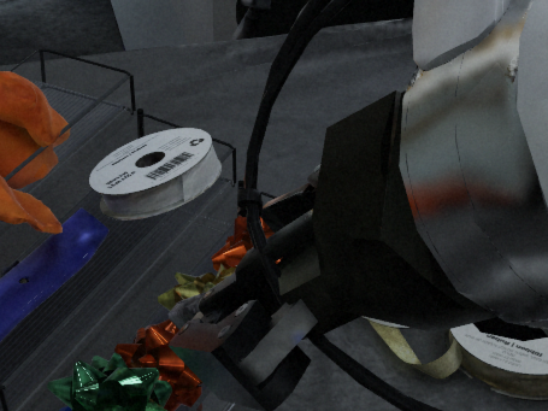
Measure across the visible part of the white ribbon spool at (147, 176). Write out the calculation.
True size ~ 7.4 cm
Opposite edges: (102, 195), (214, 150)
Size in pixels = sqrt((214 - 102)**2 + (195 - 150)**2) = 121 px
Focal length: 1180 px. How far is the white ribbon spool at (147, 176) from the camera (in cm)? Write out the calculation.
Distance = focal length * true size / size in pixels = 1180 * 7.4 / 121 = 72.2 cm
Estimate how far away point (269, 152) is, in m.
0.882
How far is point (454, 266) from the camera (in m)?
0.289
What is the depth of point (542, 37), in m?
0.250
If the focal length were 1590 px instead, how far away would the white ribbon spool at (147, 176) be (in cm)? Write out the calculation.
Distance = focal length * true size / size in pixels = 1590 * 7.4 / 121 = 97.2 cm
